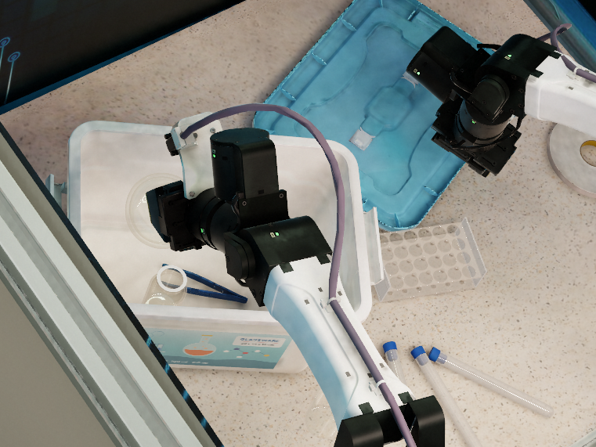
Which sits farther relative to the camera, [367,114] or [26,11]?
[367,114]

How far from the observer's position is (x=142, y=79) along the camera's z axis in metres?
2.216

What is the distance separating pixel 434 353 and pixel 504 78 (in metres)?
0.357

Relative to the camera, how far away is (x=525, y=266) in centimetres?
221.9

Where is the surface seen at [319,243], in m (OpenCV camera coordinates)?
(0.019, 0.019, 1.648)

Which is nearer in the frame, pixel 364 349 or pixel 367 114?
pixel 364 349

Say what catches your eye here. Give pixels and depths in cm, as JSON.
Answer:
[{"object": "blue tweezers", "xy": [236, 297], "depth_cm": 207.4}, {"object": "test tube rack", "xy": [467, 273], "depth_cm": 218.8}, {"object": "clear test tube", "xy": [461, 423], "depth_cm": 206.4}]

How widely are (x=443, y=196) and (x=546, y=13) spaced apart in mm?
438

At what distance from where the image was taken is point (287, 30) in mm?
2314

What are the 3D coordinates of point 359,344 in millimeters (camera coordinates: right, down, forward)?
(53, 105, 1561)

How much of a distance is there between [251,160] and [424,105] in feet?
2.196

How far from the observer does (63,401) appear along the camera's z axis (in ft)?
3.654

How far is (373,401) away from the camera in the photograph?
153.2cm

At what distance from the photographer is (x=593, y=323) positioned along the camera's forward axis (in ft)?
7.221

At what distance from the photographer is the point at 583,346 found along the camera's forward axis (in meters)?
2.180

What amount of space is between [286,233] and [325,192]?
42.2 centimetres

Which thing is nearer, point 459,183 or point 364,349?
point 364,349

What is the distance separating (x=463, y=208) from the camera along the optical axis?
88.19 inches
